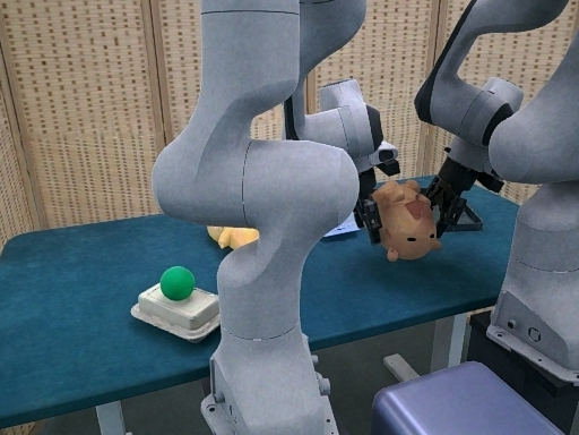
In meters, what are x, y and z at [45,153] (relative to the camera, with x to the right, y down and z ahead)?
(-0.742, -0.195, 1.531)

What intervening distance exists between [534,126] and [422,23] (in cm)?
122.6

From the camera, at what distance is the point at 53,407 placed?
2.508 ft

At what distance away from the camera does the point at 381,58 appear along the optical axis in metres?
1.79

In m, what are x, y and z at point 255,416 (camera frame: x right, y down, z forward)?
(-0.043, 0.246, 0.623)

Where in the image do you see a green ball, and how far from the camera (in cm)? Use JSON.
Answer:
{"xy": [175, 279], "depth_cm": 88.7}

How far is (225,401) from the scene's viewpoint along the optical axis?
692 mm

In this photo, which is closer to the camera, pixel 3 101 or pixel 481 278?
pixel 481 278

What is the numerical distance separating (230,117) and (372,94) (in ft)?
4.52

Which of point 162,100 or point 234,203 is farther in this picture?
point 162,100

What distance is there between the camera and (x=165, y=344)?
88.8 cm

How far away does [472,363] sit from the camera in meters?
0.79

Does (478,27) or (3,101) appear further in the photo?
(3,101)

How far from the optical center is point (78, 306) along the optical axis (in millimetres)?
1006

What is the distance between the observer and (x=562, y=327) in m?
0.78

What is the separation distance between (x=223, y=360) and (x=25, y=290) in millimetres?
605

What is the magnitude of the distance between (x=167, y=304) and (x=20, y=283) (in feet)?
1.35

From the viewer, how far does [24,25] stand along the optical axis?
1395 mm

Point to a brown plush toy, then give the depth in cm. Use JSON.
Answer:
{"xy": [403, 218], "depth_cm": 101.0}
